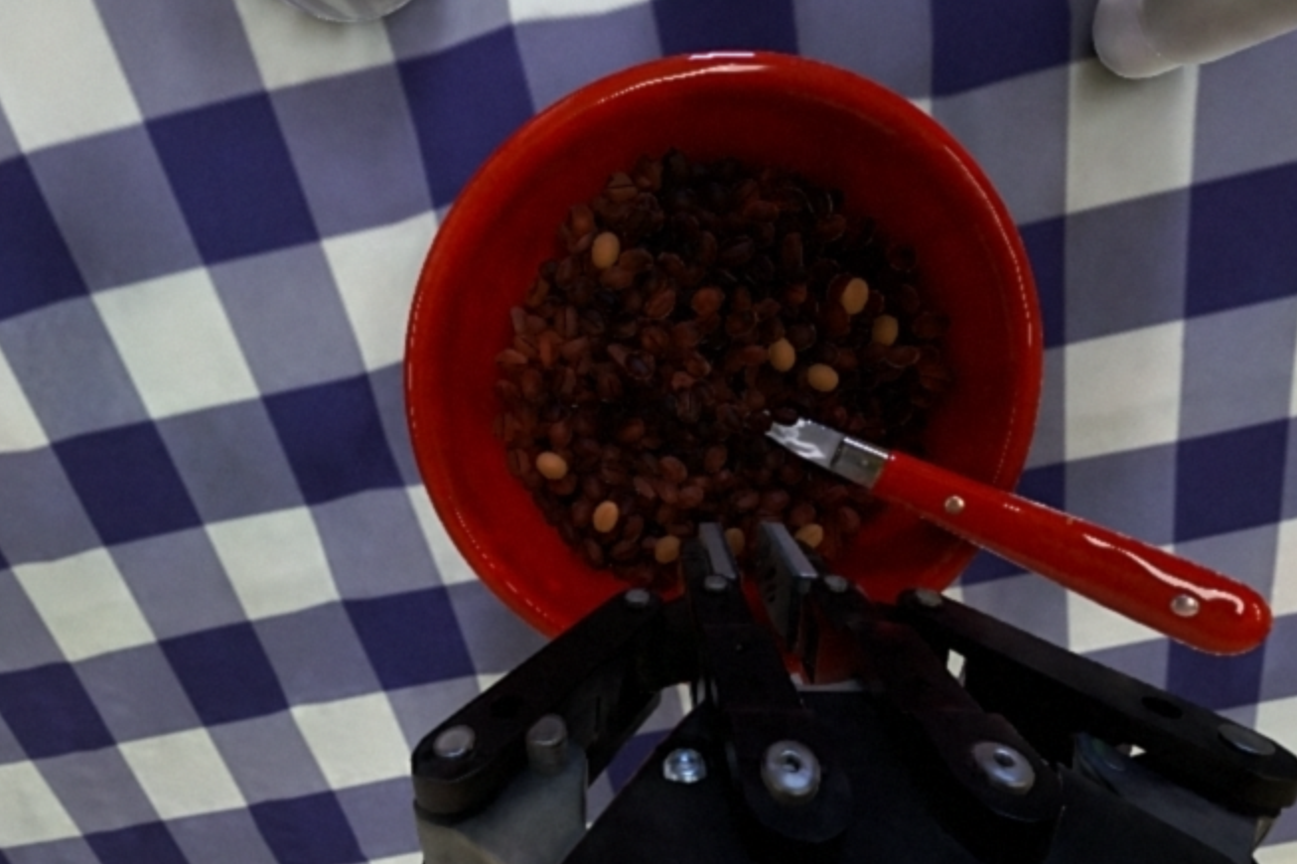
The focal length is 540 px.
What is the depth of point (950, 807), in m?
0.066
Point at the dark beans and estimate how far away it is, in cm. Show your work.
Position in the image: (708, 483)
Endpoints: (705, 445), (721, 514)
Apparent span = sqrt((721 - 705)^2 + (514 - 445)^2) = 71 px
Real span: about 2.4 cm
Depth = focal length * real span / apparent span = 540 * 2.4 / 71 = 18.3 cm
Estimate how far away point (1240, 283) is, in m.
0.184
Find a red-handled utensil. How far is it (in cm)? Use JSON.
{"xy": [1091, 553], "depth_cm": 13.0}
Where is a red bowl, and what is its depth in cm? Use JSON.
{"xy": [513, 187], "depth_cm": 12.4}
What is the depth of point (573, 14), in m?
0.161
